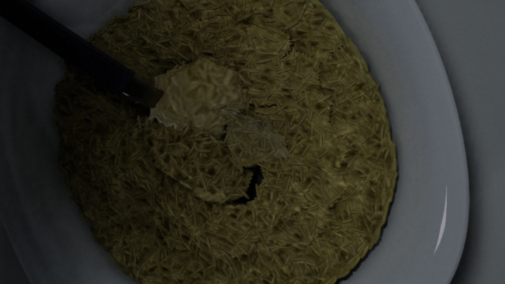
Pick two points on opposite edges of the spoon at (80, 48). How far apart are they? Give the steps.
Actual size ≈ 1.2 cm
Endpoints: (70, 64), (86, 40)
Size in pixels = √((86 - 70)² + (64 - 40)²) = 29 px
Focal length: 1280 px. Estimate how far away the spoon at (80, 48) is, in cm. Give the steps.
Distance = focal length · actual size / size in pixels = 1280 · 1.2 / 29 = 53.0 cm
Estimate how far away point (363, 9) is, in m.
0.517
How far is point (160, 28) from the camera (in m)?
0.560
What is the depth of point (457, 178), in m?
0.507
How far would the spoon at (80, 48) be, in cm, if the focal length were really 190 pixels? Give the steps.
Distance = focal length · actual size / size in pixels = 190 · 1.2 / 29 = 7.9 cm
